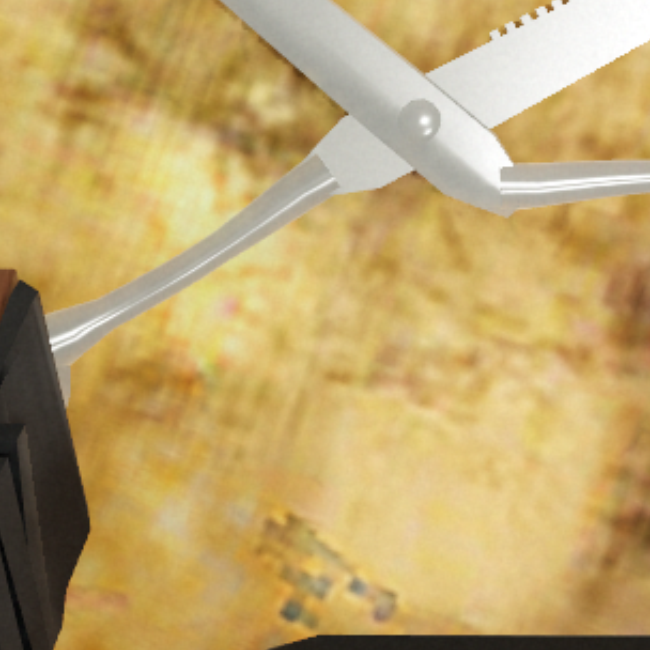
1. What's the depth of the silver thinning shears at [467, 165] in this frame?
(1) 334 mm
(2) 76 mm
(3) 36 mm
(4) 159 mm
(4)
2. Report the depth value at pixel [437, 116].
(1) 96 mm
(2) 158 mm
(2)
3. What distance separates the silver thinning shears at [467, 165] from pixel [5, 349]?
(1) 72 mm
(2) 48 mm
(1)
